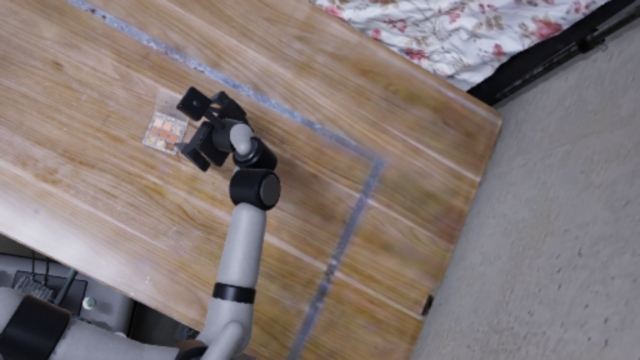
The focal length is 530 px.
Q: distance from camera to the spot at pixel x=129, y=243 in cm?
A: 100.8cm
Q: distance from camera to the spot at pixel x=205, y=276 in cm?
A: 102.9cm
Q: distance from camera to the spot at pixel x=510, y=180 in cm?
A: 109.1cm
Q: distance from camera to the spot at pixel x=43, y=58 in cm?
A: 104.0cm
